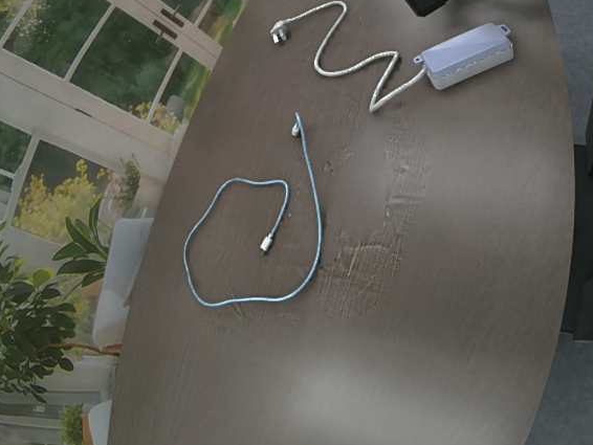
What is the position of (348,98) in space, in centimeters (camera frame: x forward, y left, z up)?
(43.1, -7.2, 17.1)

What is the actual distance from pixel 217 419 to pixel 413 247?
1.101 feet

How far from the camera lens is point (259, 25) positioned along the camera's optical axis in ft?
2.215

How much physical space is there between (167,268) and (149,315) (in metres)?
0.096

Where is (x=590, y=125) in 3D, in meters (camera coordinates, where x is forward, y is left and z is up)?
(0.601, -0.780, 0.263)

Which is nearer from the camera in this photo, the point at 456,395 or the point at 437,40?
the point at 456,395

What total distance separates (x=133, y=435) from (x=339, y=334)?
47.6 cm

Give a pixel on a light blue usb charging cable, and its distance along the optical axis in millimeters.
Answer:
(294, 129), 435 millimeters

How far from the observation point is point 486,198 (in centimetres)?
28.3

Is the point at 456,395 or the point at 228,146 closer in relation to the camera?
the point at 456,395

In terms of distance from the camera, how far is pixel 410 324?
0.290 m

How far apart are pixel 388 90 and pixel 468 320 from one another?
296 millimetres

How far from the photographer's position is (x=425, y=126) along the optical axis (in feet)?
1.139

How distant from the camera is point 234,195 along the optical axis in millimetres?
504

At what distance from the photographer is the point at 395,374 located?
280 millimetres

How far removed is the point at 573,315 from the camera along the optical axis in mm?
589

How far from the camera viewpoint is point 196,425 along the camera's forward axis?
39.9 centimetres

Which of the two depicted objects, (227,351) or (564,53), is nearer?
(227,351)

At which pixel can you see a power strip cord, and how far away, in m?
[393, 62], 0.391 m
